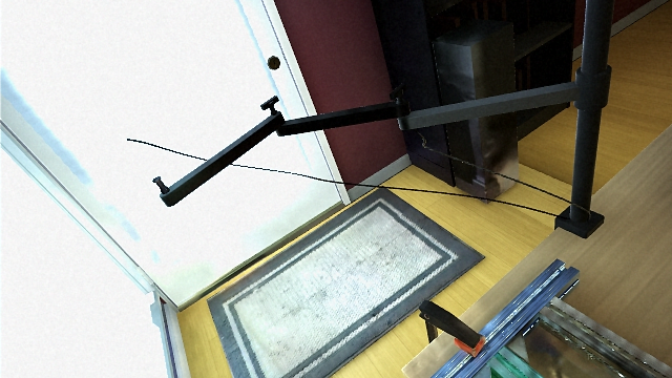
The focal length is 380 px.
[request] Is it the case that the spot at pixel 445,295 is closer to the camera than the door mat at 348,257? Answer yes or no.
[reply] yes
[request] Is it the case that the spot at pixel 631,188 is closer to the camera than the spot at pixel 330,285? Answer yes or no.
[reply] yes
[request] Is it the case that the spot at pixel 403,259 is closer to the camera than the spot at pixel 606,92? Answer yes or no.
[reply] no
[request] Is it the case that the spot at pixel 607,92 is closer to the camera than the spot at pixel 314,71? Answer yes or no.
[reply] yes
